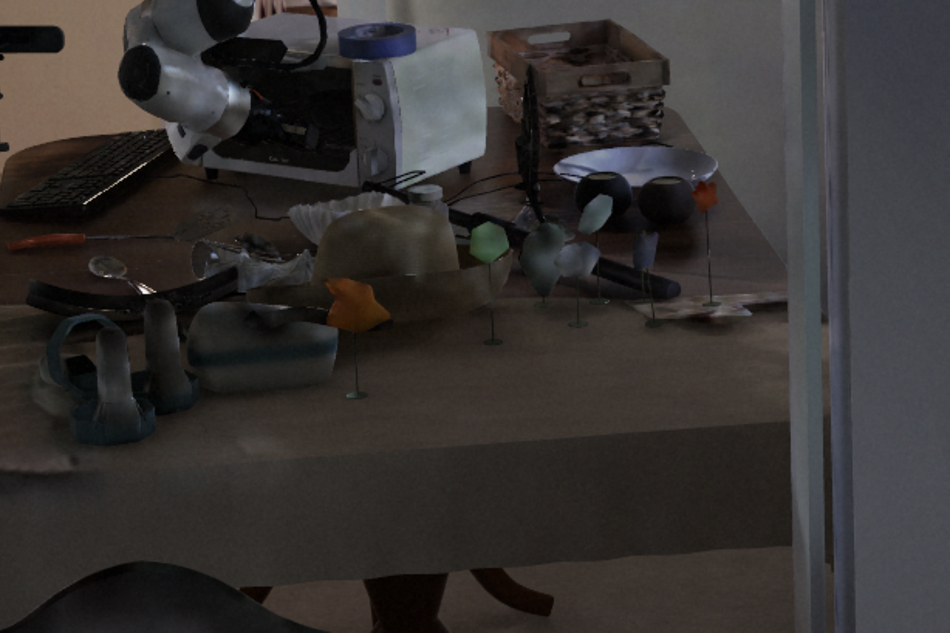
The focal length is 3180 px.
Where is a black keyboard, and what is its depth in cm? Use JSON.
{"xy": [138, 153], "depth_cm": 461.7}
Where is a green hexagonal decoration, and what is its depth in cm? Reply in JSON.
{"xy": [491, 240], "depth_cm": 367.1}
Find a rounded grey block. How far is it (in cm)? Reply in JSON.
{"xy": [229, 335], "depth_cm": 355.3}
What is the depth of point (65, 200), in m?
4.378
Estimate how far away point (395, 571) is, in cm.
338.9
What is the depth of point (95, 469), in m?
3.357
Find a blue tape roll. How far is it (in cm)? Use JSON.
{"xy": [392, 34], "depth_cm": 438.5}
